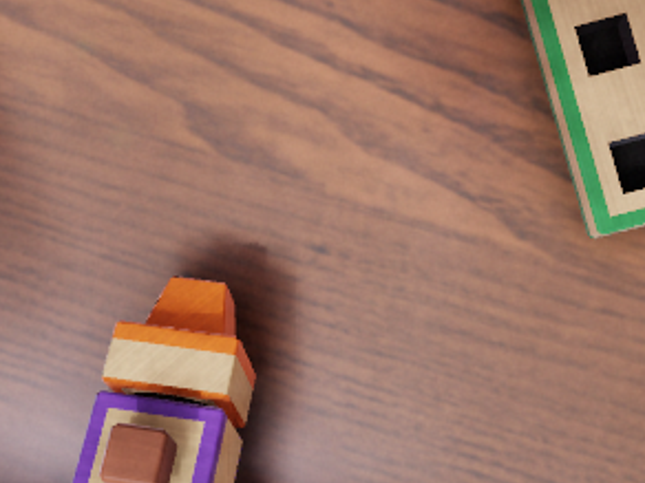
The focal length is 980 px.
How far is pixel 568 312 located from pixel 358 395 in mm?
62

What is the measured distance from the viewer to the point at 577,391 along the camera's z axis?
0.262 metres

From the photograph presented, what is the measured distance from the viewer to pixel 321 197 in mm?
273

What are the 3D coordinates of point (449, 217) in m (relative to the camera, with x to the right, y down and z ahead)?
(0.035, -0.007, 0.269)

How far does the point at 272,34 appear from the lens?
0.278m

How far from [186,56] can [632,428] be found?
16.1cm

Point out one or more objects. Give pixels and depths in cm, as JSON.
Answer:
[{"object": "purple-bordered block", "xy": [127, 464], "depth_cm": 21.6}, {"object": "cap", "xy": [162, 356], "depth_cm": 23.7}]

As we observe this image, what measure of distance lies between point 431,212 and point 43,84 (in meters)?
0.117

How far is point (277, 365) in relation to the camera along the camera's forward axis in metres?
0.270

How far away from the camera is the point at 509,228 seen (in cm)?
26.7

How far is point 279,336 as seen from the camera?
0.271m

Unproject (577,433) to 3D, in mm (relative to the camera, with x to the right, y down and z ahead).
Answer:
(69, 52, 261)

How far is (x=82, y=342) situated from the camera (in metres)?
0.276

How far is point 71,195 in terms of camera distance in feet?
0.918
